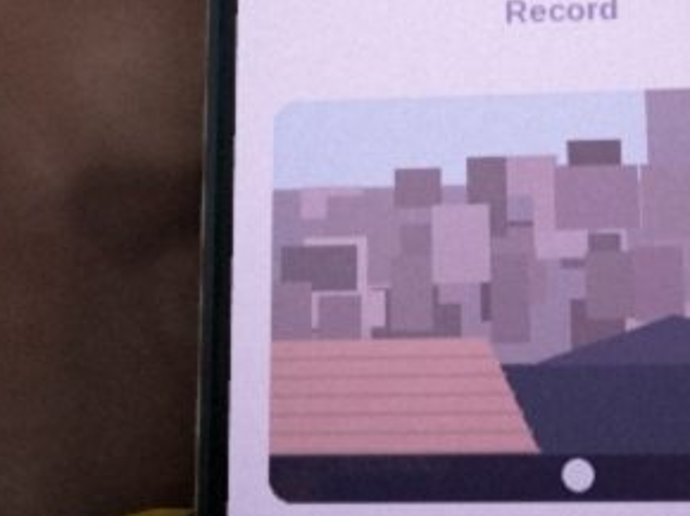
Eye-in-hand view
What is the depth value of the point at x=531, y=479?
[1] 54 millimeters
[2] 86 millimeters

2

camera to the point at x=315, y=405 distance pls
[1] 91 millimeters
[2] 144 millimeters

1

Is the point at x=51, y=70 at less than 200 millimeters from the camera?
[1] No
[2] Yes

2

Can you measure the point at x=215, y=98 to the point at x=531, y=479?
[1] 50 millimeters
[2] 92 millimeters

1

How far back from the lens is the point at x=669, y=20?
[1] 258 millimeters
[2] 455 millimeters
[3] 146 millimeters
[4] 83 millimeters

4

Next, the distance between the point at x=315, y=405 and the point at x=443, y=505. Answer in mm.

16 millimeters

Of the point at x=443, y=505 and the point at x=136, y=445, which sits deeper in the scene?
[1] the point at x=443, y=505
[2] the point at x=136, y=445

2

